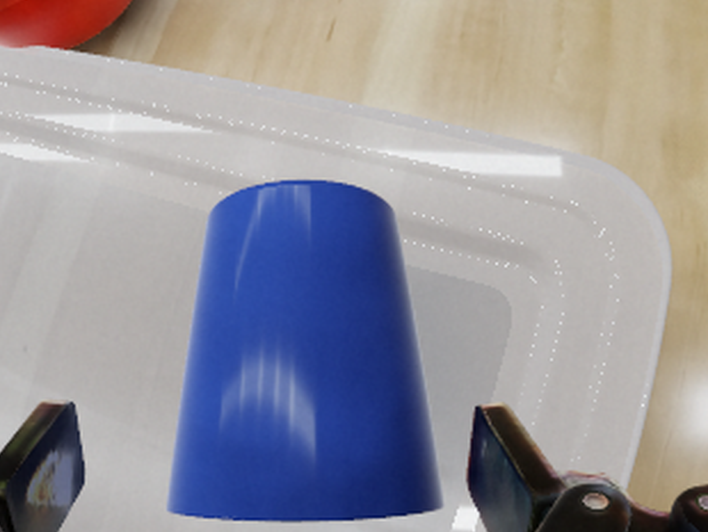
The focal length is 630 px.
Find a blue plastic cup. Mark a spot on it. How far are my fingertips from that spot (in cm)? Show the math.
Where the fingertips would meet: pixel (273, 419), depth ≈ 13.7 cm
Blue plastic cup: pixel (309, 286), depth ≈ 16.4 cm
Forward = object depth - fingertip depth = 16.4 - 13.7 = 2.7 cm
Right of the fingertips ≈ 0.9 cm
Down from the fingertips ≈ -2.7 cm
Distance = √(forward² + right² + down²) = √(2.7² + 0.9² + (-2.7)²) = 3.9 cm
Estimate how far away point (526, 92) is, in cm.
25.3
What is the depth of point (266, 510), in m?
0.134
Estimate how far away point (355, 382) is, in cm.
15.2
